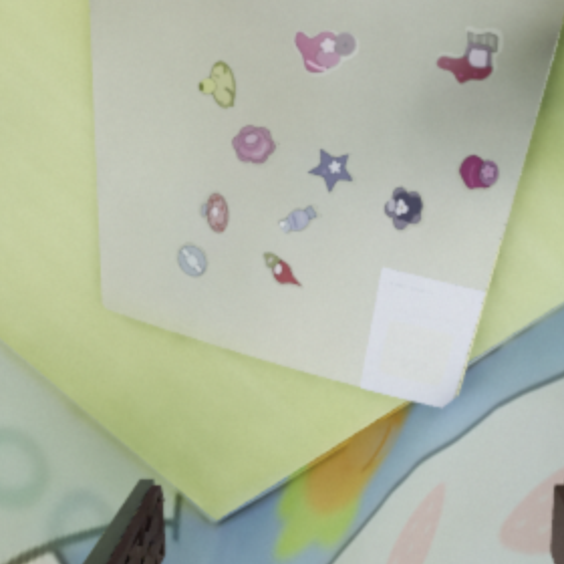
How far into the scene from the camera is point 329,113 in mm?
340

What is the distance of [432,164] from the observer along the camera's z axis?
0.336 meters

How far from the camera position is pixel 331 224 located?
37.2cm

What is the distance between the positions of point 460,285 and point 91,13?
0.258 m

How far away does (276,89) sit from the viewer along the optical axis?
0.343 meters

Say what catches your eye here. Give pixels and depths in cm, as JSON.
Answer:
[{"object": "small yellow sticker", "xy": [220, 71], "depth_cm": 34.9}, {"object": "dark flower sticker", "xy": [409, 214], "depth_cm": 35.4}, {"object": "toadstool sticker", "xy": [492, 45], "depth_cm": 29.7}]

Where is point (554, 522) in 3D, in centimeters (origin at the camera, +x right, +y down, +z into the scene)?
(6.6, 5.8, 15.3)

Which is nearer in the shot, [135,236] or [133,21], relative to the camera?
[133,21]

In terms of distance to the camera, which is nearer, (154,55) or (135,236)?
(154,55)

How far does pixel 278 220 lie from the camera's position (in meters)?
0.382

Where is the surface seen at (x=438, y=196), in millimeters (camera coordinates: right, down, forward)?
(86, -47, 344)

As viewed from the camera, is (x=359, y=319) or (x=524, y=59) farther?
(x=359, y=319)

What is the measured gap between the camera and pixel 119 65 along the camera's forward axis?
37.0 cm

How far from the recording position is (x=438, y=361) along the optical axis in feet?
1.301

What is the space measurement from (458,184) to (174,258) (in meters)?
0.189

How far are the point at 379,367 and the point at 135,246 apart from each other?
175 mm

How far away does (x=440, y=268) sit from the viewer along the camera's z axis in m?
0.365

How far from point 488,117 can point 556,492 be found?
0.709ft
